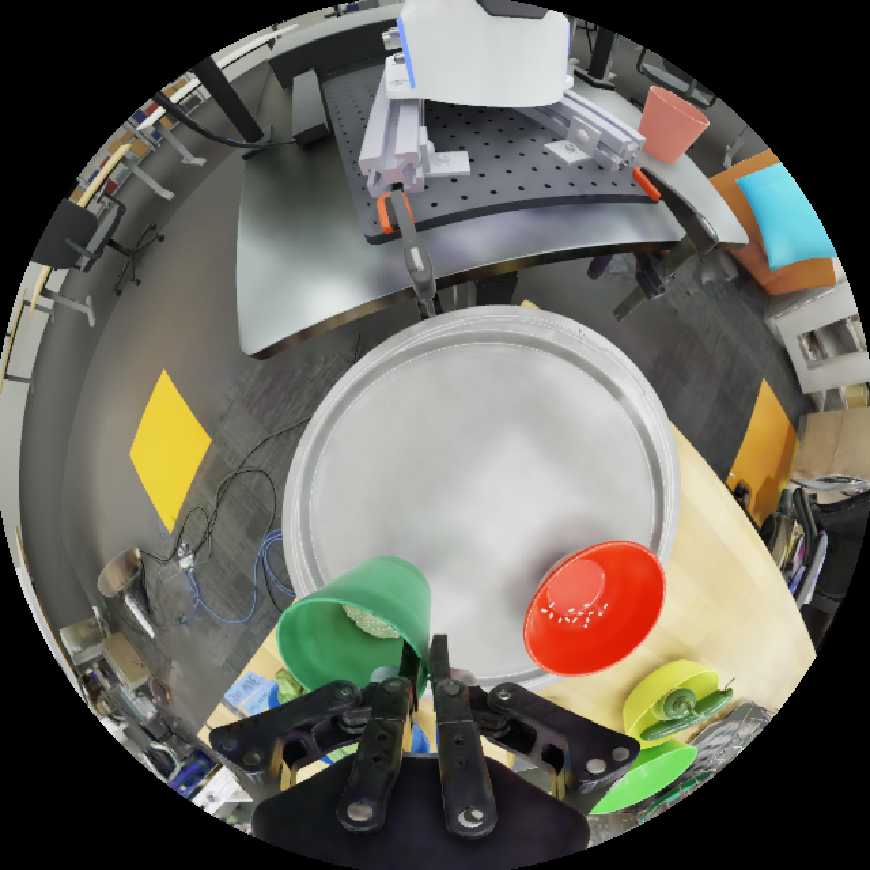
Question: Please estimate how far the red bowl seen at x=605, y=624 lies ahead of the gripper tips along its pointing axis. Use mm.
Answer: 59

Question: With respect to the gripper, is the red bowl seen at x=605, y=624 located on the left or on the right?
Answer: right

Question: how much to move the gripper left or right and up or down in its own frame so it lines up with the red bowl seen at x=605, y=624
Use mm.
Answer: 142 to the right and 44 down

